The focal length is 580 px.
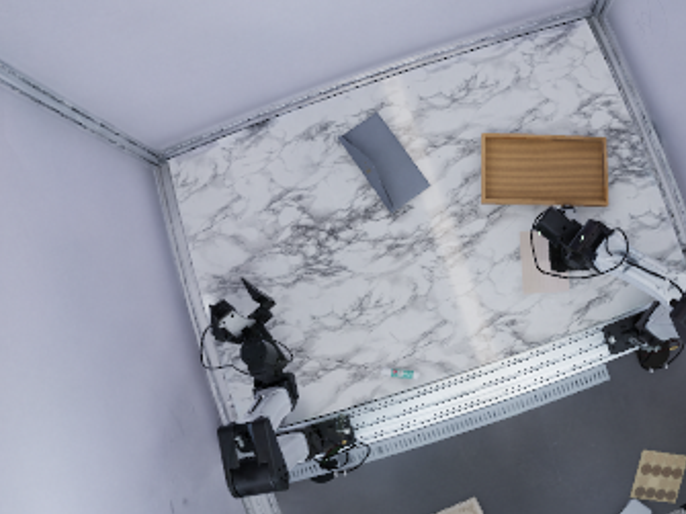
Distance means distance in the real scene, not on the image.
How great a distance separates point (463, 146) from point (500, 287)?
0.33 meters

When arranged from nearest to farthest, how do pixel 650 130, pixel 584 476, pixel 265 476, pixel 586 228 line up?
pixel 265 476 → pixel 586 228 → pixel 584 476 → pixel 650 130

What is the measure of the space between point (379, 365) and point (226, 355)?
14.34 inches

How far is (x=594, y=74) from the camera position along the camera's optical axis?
1.25 metres

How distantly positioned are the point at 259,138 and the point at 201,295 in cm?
40.2

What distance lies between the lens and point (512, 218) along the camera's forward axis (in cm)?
125.9

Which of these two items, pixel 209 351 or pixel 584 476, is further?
pixel 209 351

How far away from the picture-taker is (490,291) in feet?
4.11

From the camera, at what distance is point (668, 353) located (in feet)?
3.83

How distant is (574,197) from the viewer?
4.032 ft

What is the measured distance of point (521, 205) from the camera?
4.127ft

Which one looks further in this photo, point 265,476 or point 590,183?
point 590,183

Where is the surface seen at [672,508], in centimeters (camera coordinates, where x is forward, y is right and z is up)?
(112.6, 75.1, -60.7)

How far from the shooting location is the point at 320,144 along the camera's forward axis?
1358mm

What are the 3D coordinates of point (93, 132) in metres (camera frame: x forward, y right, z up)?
(1.182, -0.552, 0.264)

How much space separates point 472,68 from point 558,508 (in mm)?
1051

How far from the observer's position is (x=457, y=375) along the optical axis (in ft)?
4.11
